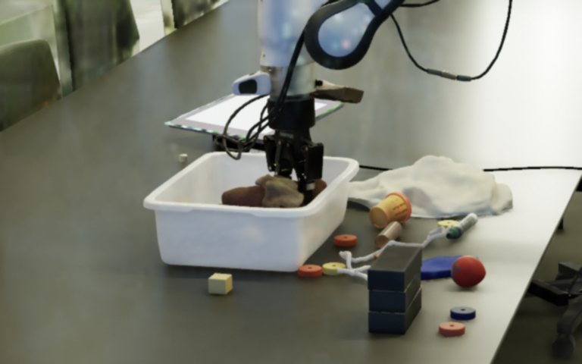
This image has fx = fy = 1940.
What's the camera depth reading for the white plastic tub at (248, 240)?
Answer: Approx. 2.93 m.
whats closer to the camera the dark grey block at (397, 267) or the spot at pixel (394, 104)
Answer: The dark grey block at (397, 267).
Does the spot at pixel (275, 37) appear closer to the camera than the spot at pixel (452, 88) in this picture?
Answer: Yes.
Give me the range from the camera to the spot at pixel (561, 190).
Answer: Approx. 3.42 m.
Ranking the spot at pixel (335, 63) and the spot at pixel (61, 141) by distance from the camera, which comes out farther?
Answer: The spot at pixel (61, 141).
